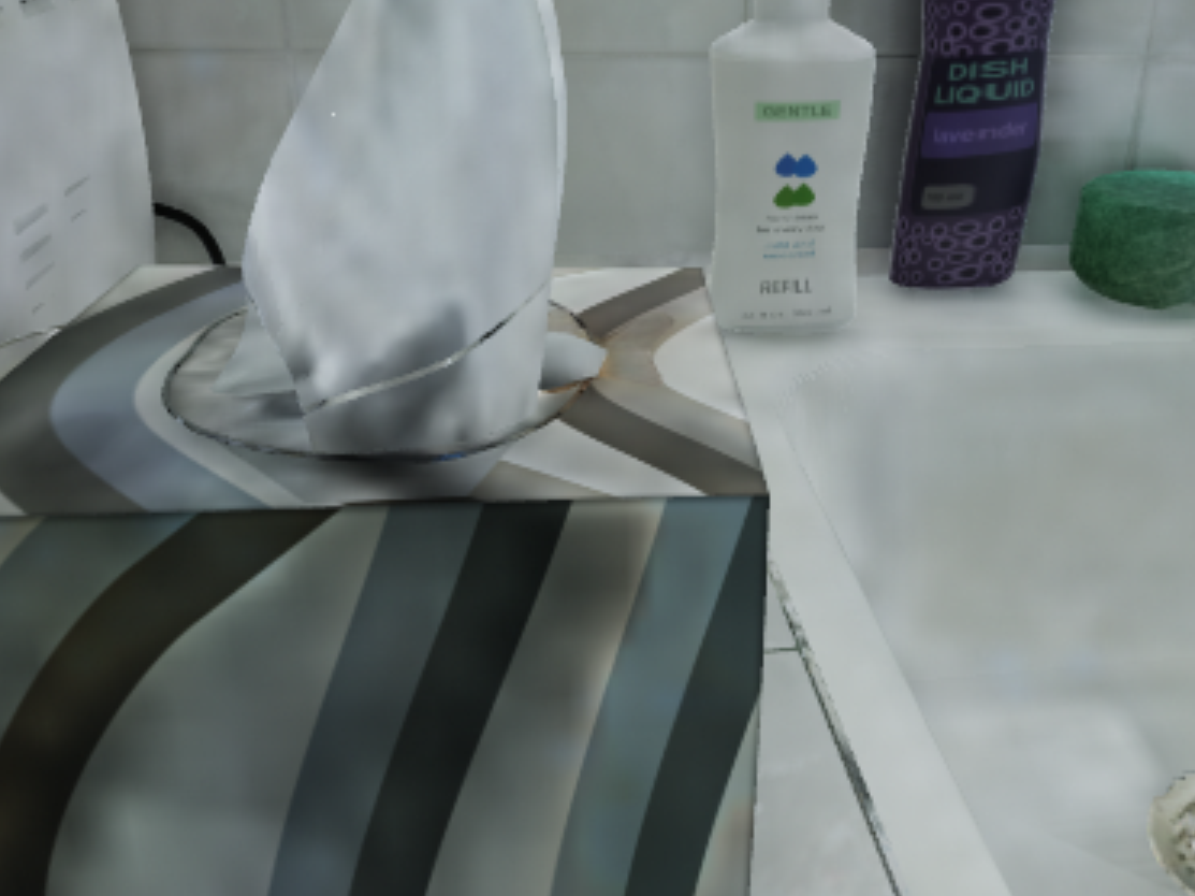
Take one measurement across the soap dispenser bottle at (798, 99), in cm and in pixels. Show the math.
Actual size ≈ 7.2 cm
Edge pixels: (711, 98), (872, 101)
Size in the image = √((872 − 711)² + (101 − 98)²) = 161 px
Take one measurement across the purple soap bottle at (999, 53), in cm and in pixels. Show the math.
Actual size ≈ 6.4 cm
Edge pixels: (921, 46), (1046, 58)
Size in the image = √((1046 − 921)² + (58 − 46)²) = 126 px
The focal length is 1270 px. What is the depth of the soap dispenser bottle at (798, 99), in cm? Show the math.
Distance from the camera = focal length × actual size / size in the image = 1270 × 7.2 / 161 = 56.8 cm
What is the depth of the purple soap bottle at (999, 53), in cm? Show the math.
Distance from the camera = focal length × actual size / size in the image = 1270 × 6.4 / 126 = 64.5 cm
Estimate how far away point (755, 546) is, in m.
0.17
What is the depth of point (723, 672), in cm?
17.5
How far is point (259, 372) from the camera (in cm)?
17.8
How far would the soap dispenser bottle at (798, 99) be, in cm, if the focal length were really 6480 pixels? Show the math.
Distance from the camera = focal length × actual size / size in the image = 6480 × 7.2 / 161 = 289.8 cm
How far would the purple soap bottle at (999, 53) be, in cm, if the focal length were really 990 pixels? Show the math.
Distance from the camera = focal length × actual size / size in the image = 990 × 6.4 / 126 = 50.3 cm
